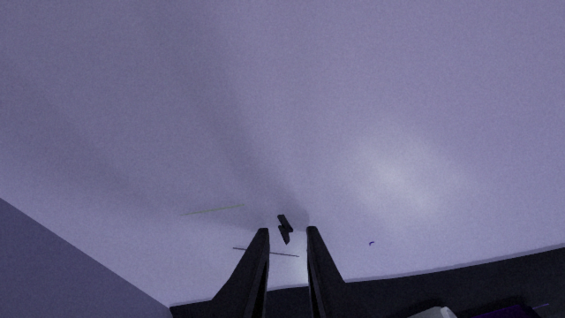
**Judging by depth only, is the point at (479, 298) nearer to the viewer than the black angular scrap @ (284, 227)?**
no

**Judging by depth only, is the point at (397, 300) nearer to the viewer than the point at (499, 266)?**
no

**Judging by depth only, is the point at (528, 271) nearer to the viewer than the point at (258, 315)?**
no

